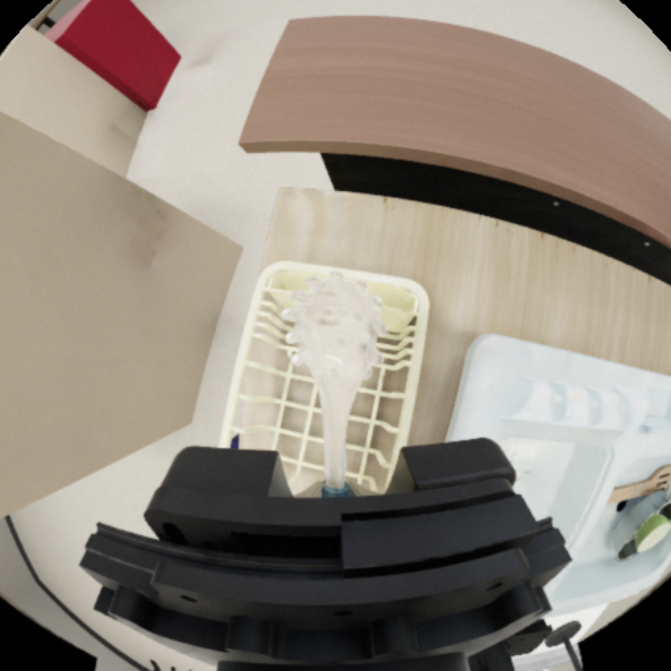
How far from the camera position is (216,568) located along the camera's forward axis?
32mm

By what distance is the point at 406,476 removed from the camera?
4.7cm

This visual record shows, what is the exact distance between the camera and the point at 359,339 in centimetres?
11.9

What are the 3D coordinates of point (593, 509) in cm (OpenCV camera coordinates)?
(20.8, 14.1, 15.1)

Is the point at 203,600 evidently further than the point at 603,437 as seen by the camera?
No

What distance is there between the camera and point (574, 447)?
200mm

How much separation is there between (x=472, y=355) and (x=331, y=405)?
0.310ft

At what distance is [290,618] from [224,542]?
0.052ft

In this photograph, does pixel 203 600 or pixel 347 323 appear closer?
pixel 203 600

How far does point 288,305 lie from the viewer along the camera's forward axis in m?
0.245

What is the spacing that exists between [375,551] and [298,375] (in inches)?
9.25

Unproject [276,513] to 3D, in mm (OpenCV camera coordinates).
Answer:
(-8, 25, 36)

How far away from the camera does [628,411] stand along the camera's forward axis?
13.3 cm

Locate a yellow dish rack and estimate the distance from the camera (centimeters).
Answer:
[396,288], 21.5 centimeters

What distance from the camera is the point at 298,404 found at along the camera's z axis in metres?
0.258

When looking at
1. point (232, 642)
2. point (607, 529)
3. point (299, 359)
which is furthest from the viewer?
point (607, 529)

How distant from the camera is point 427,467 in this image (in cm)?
4.5

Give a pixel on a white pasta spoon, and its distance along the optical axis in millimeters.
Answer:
(344, 332), 122 millimeters
